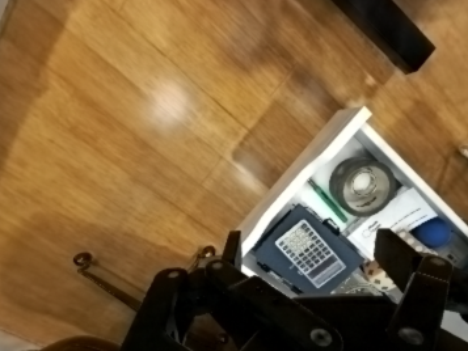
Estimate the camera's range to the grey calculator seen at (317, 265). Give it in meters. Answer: 0.459 m
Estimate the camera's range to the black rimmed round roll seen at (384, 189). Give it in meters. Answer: 0.420 m
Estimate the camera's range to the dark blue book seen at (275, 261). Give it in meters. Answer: 0.464 m
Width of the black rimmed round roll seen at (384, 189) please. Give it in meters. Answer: 0.108 m
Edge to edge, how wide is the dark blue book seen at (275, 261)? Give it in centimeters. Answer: 12.9 cm
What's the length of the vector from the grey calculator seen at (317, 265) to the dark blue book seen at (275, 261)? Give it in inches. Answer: 3.1 in
